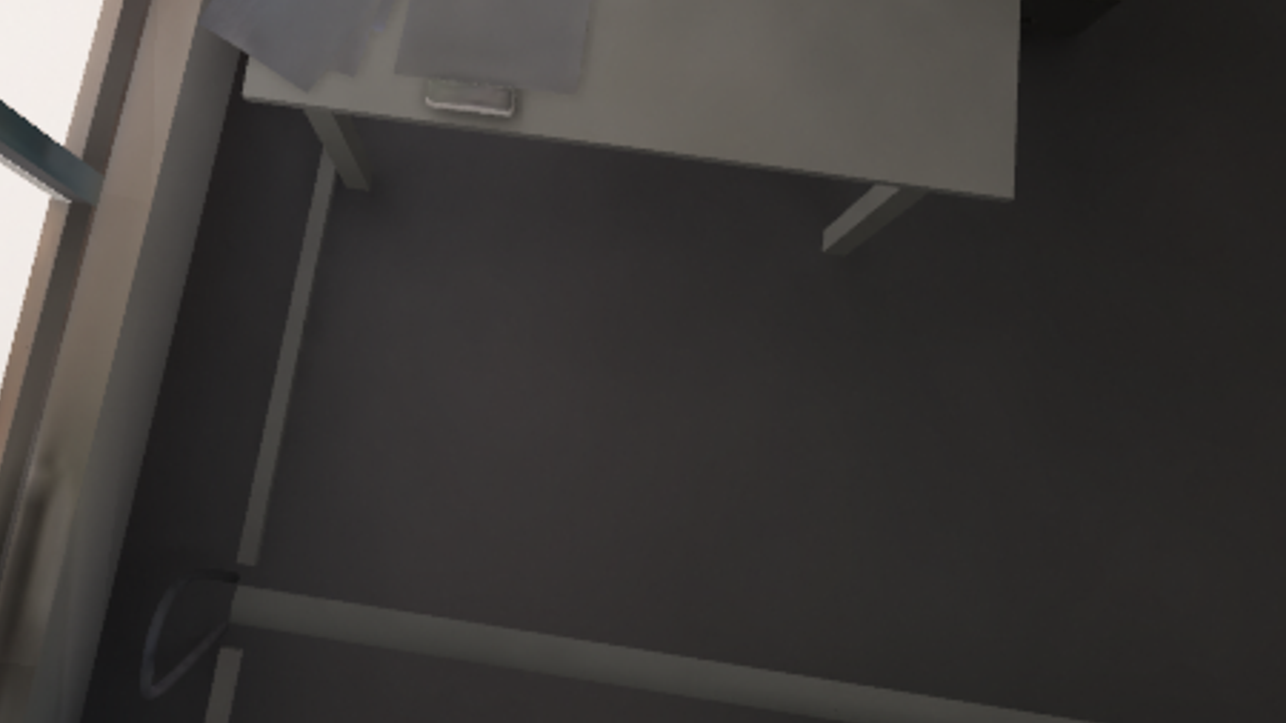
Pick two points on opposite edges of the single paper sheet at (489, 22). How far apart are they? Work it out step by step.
Real size ≈ 28.6 cm
Opposite edges: (405, 13), (585, 34)
Size in pixels = sqrt((585 - 405)^2 + (34 - 13)^2) = 181 px
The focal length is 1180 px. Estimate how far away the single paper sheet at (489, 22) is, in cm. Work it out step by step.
Depth = focal length * real size / size in pixels = 1180 * 28.6 / 181 = 186.5 cm
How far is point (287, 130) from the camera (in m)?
2.565
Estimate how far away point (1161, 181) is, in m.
2.652
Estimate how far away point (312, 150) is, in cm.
255.8
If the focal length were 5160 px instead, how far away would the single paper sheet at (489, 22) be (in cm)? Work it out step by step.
Depth = focal length * real size / size in pixels = 5160 * 28.6 / 181 = 815.3 cm
